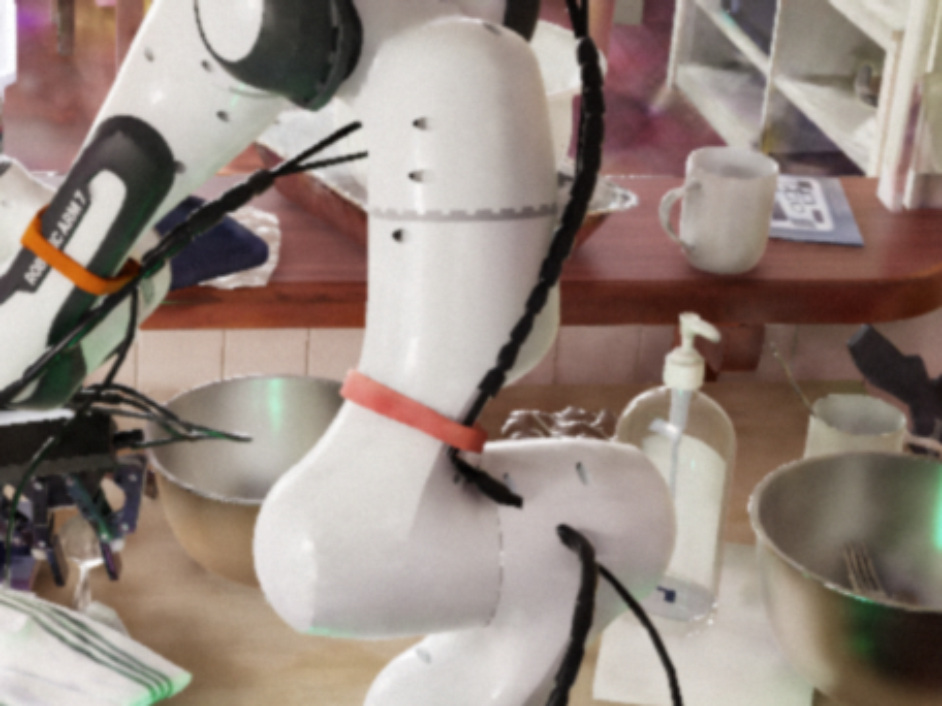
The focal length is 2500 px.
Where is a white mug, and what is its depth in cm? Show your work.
Location: (734, 211)
Edges: (704, 269), (729, 146)
Size in pixels = sqrt((729 - 704)^2 + (269 - 146)^2) = 126 px
Real size ≈ 11.9 cm
Distance from the camera = focal length * real size / size in pixels = 2500 * 11.9 / 126 = 236.1 cm
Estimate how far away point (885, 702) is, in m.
1.884
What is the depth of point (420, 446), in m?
1.407
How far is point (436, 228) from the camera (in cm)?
139.5
